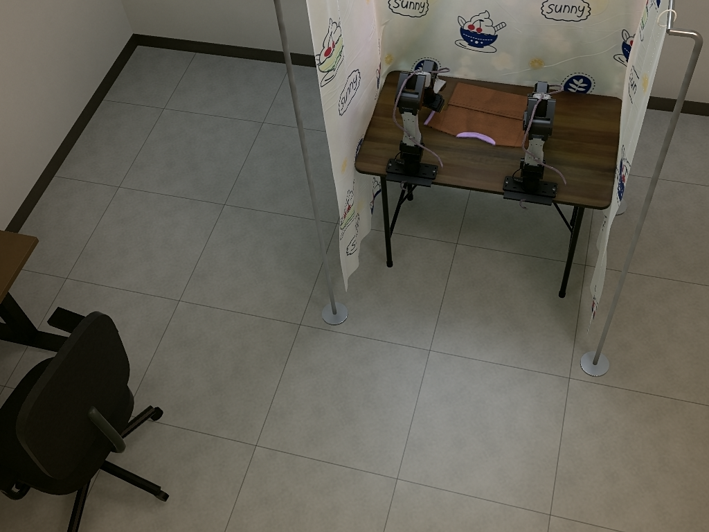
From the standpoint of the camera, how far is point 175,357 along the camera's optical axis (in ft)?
11.95

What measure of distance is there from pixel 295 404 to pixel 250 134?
1.66 meters

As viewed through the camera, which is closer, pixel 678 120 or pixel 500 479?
pixel 500 479

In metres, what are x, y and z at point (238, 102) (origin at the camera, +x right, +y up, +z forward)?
(-0.654, 0.920, 4.592)

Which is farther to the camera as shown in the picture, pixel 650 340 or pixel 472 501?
pixel 650 340

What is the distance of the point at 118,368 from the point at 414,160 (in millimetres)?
1327

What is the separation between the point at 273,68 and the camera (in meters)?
4.74

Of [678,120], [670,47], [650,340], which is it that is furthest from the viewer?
[678,120]

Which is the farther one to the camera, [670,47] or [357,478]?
[670,47]

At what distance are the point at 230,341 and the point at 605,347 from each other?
1646 millimetres

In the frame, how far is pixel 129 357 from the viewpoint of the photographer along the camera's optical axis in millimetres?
3665

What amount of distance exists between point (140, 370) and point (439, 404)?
1.33m

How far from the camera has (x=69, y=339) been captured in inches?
94.79

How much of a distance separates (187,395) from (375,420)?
2.709ft

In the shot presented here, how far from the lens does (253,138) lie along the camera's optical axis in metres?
4.41

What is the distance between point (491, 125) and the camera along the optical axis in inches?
129.71

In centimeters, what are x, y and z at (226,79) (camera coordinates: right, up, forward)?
(-74.4, 108.2, 471.7)

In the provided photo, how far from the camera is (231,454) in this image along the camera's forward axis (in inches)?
131.96

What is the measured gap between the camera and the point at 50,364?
236.2cm

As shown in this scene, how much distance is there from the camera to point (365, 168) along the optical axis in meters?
3.22

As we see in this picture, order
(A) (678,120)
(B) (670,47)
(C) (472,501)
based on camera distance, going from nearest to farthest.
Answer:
(C) (472,501), (B) (670,47), (A) (678,120)

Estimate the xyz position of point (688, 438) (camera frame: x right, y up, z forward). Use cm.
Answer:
(132.7, -68.6, 323.4)

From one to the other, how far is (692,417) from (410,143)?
1591 millimetres
